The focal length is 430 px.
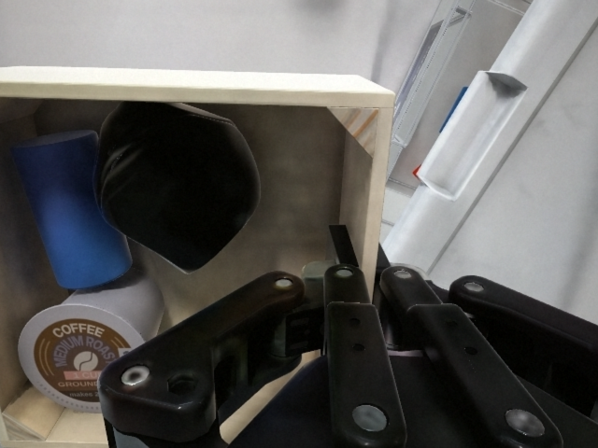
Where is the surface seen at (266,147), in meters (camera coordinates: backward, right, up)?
(-0.173, -0.013, 0.031)

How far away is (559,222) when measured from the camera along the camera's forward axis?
0.761ft

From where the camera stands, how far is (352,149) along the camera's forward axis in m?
0.153

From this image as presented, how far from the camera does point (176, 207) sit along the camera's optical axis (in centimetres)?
13.2

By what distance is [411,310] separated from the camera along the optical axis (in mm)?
105

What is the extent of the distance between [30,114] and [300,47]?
0.638ft

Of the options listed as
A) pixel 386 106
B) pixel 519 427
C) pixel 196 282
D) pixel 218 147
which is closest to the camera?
pixel 519 427

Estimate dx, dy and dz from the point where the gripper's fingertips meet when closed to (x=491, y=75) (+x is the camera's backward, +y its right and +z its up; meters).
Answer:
(-0.033, 0.070, 0.080)

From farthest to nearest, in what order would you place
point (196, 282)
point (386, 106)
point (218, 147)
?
1. point (196, 282)
2. point (218, 147)
3. point (386, 106)

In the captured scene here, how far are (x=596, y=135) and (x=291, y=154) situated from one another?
0.153m

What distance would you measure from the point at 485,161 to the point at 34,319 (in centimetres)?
20.5

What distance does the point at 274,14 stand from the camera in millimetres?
295

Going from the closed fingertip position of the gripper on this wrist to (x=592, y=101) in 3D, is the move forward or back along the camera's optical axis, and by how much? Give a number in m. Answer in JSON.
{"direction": "forward", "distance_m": 0.037}

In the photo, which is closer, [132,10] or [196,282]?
[196,282]

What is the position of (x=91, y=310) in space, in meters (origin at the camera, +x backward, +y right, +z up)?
(-0.150, -0.074, -0.031)

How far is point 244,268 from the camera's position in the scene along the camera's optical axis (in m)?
0.193

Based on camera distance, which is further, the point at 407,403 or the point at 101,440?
the point at 101,440

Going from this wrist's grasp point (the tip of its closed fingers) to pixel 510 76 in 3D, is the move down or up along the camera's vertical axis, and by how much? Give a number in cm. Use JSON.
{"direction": "up", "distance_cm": 7.7}

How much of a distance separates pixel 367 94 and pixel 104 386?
90 millimetres

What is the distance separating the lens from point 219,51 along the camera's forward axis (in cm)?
30.2

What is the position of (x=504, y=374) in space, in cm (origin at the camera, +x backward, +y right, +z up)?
(-8.3, 3.8, -2.8)

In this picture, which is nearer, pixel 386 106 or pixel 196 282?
pixel 386 106

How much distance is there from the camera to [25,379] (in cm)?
16.3

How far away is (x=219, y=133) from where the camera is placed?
136 mm

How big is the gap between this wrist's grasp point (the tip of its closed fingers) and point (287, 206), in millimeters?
32

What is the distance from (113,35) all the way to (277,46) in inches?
4.50

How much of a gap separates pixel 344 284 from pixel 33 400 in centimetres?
13.3
